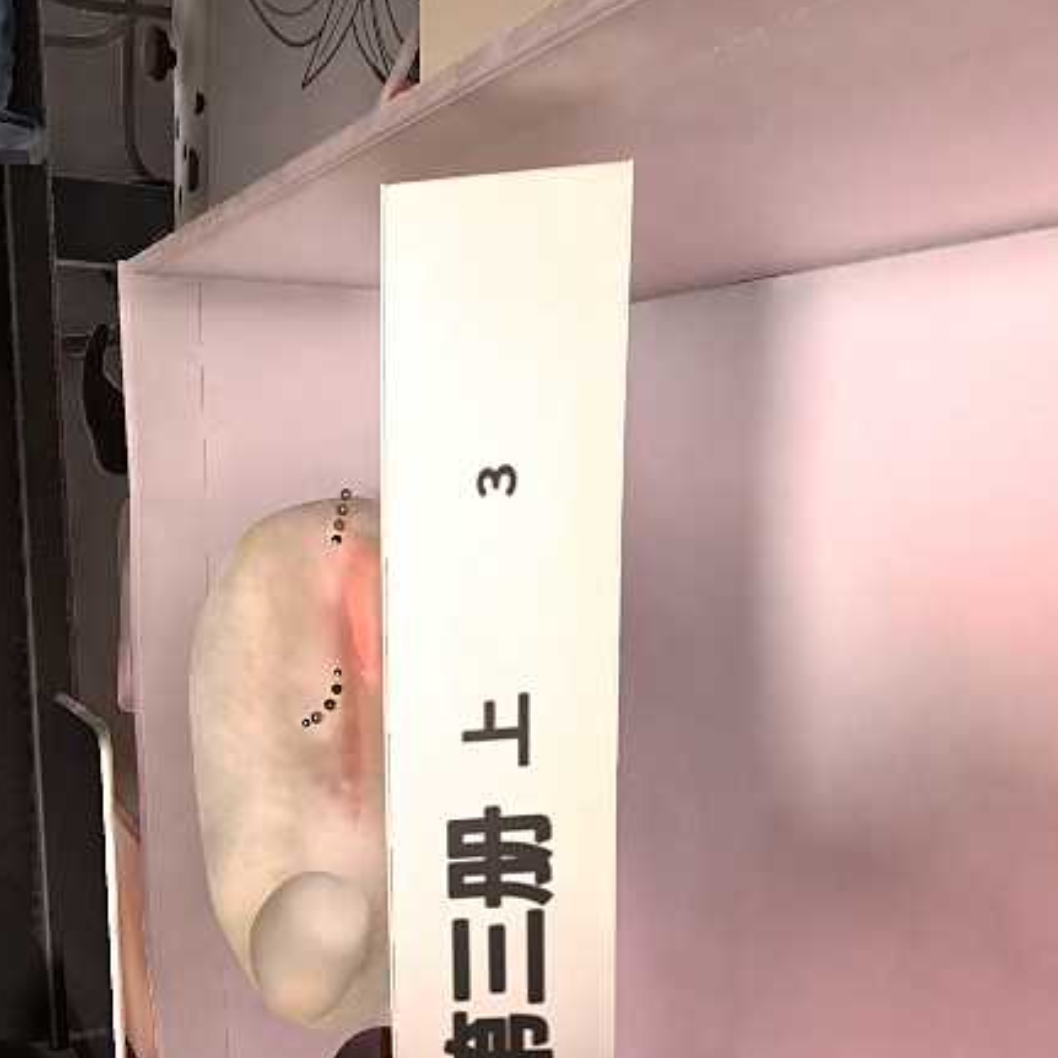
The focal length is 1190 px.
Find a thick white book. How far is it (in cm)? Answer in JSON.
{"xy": [477, 303], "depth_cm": 10.7}
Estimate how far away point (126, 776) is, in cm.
34.7
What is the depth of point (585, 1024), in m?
0.12
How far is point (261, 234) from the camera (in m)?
0.17
